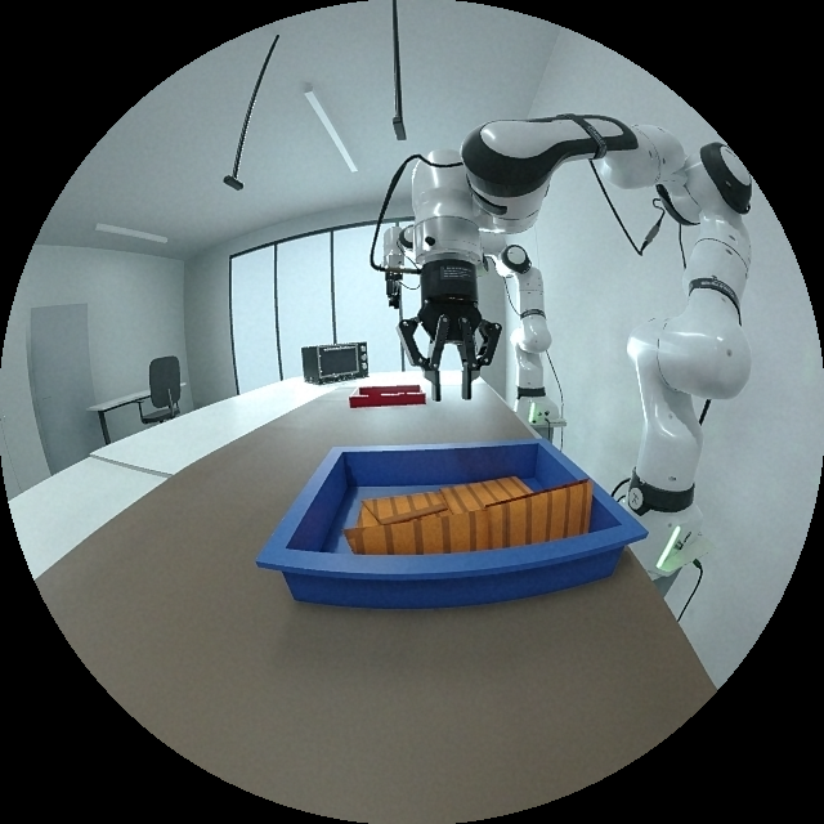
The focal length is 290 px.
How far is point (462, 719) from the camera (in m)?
0.114
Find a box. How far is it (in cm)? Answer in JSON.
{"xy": [383, 399], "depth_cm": 102.8}
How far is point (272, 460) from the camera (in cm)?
58.3
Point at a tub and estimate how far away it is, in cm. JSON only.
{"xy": [322, 560], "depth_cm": 20.9}
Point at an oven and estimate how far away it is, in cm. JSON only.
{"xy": [355, 363], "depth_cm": 174.0}
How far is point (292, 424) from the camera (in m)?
0.857
